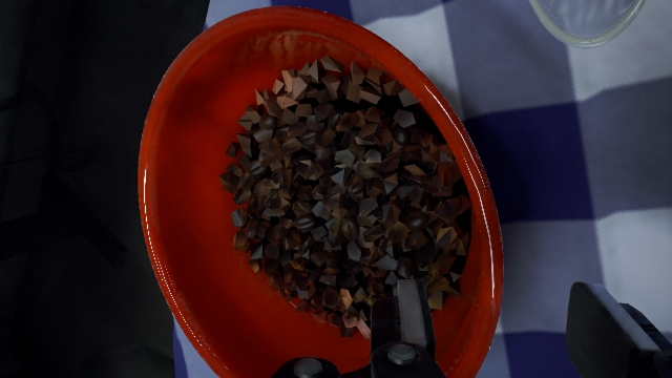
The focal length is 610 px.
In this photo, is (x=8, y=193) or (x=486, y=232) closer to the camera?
(x=486, y=232)

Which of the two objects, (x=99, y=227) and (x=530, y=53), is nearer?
(x=530, y=53)

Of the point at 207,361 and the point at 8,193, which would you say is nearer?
the point at 207,361

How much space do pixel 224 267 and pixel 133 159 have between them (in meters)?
1.312

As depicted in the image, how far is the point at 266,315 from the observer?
0.283 meters

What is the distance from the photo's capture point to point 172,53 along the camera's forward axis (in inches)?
53.54

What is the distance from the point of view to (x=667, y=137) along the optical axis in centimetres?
19.8

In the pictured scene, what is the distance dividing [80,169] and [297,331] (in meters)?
1.512

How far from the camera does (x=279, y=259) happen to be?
0.281 meters

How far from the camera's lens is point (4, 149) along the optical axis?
162.4 centimetres

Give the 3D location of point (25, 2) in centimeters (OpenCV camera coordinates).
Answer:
(-71.8, -43.2, 141.2)

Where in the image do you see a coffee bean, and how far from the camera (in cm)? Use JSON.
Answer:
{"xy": [417, 218], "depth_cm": 23.1}

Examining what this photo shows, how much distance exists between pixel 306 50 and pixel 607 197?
4.81 inches

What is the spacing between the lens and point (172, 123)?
255 millimetres

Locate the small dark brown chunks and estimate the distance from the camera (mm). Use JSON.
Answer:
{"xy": [335, 289], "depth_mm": 266}

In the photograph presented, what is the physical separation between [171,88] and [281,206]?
0.067 meters

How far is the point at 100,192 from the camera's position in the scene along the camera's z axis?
1.622m

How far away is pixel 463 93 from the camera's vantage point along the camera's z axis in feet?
0.766

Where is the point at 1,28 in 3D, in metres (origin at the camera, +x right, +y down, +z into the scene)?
(-0.771, -0.369, 1.406)
